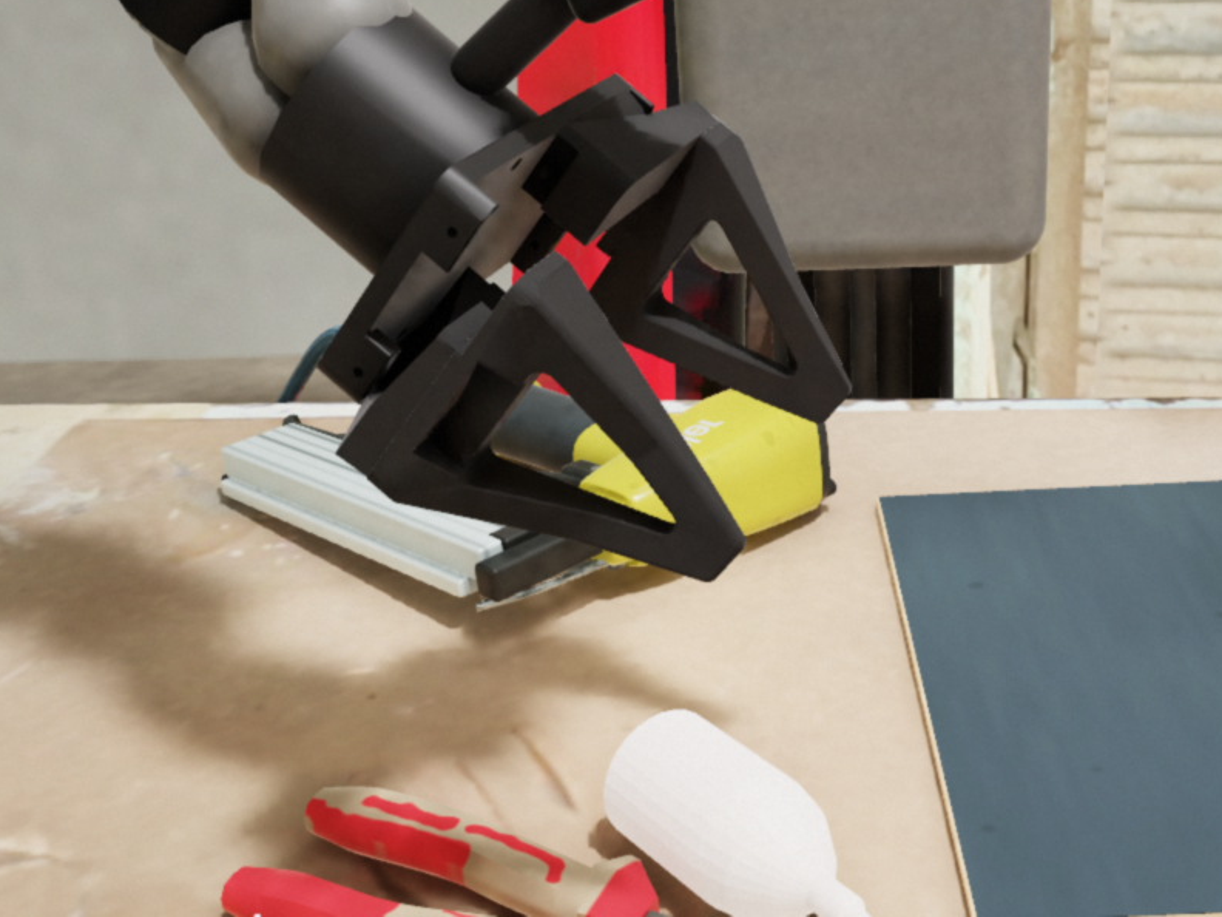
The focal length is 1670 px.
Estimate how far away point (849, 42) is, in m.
0.739
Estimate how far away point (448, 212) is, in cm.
35.6
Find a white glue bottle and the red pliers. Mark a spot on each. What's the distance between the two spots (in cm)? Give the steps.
White glue bottle: at (716, 835), depth ≈ 43.1 cm
Red pliers: at (440, 849), depth ≈ 46.1 cm
Offset in the image plane ≈ 7.7 cm
Depth offset = 46.1 − 43.1 = 3.0 cm
Straight-line distance = √(offset in the image plane² + depth offset²) = √(7.7² + 3.0²) = 8.3 cm
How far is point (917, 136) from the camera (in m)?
0.754
